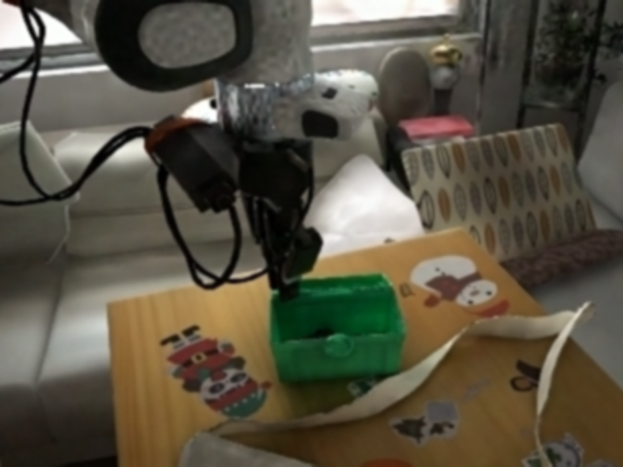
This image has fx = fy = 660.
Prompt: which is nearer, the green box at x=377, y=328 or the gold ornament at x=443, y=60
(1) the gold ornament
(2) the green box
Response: 2

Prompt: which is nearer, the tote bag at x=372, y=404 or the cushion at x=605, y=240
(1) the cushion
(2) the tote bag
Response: 2

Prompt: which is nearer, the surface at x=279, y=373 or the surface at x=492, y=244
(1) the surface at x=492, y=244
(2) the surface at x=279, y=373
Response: 2

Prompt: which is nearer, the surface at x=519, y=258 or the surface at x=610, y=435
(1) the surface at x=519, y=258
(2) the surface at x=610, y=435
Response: 2

